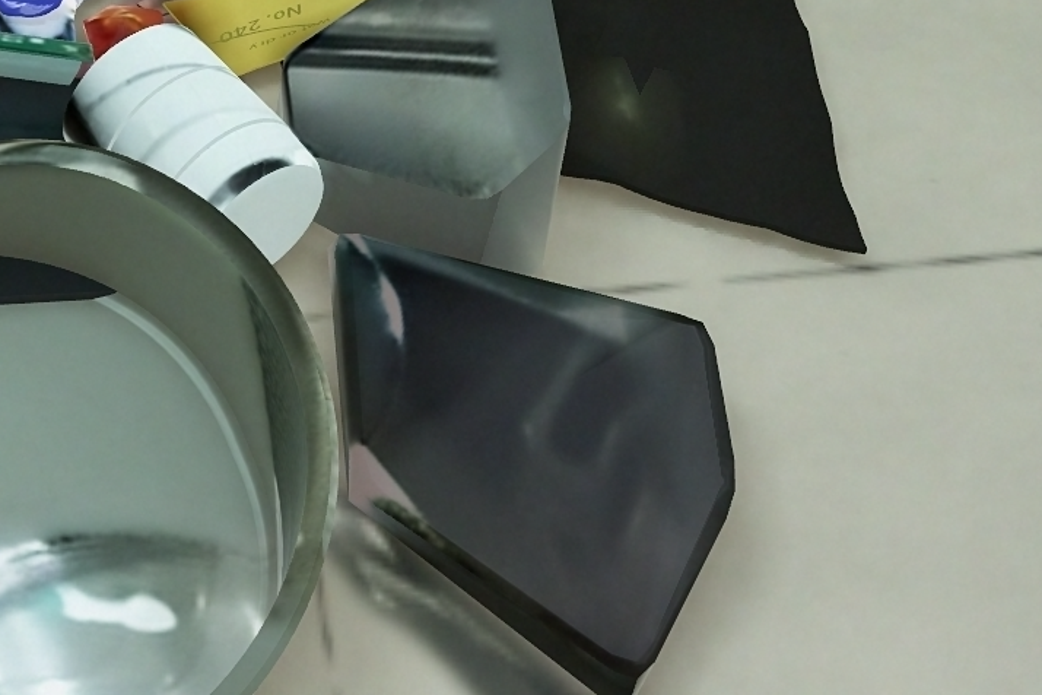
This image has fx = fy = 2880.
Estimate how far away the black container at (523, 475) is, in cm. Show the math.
Physical size ≈ 15.2 cm
Endpoints: (343, 430), (723, 525)
Size in the image = √((723 − 343)² + (525 − 430)²) = 392 px
Distance from the camera = focal length × physical size ÷ size in the image = 2880 × 15.2 ÷ 392 = 111.7 cm
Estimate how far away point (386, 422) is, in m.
1.138
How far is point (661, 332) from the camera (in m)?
1.118
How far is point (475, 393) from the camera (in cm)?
113.1
